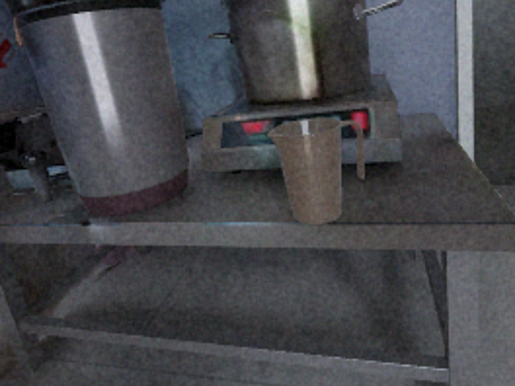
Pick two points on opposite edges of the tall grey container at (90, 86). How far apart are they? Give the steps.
Real span ≈ 33.9 cm
Edge pixels: (78, 0), (114, 216)
Span in pixels = √((114 - 78)² + (216 - 0)²) = 219 px
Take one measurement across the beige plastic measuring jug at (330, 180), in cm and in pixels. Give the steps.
Real span ≈ 13.8 cm
Edge pixels: (311, 119), (341, 214)
Span in pixels = √((341 - 311)² + (214 - 119)²) = 100 px
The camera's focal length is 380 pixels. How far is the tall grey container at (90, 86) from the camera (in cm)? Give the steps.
Depth = focal length · real span / span in pixels = 380 · 33.9 / 219 = 58.8 cm
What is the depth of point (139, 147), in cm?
60.4
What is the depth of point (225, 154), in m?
0.70
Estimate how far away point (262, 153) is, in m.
0.68
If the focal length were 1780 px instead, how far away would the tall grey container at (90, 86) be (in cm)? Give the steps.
Depth = focal length · real span / span in pixels = 1780 · 33.9 / 219 = 275.5 cm
